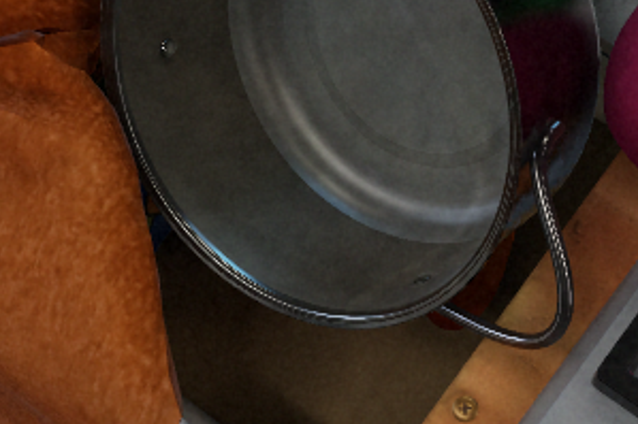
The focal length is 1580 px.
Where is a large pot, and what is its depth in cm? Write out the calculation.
Pixel: (280, 84)
Edges: (108, 96), (597, 96)
Size in the image = 597 − 108 = 489 px
True size ≈ 13.5 cm
Depth = focal length × true size / size in the image = 1580 × 13.5 / 489 = 43.6 cm
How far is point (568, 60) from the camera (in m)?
0.40
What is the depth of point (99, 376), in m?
0.43
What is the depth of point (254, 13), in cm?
47.4
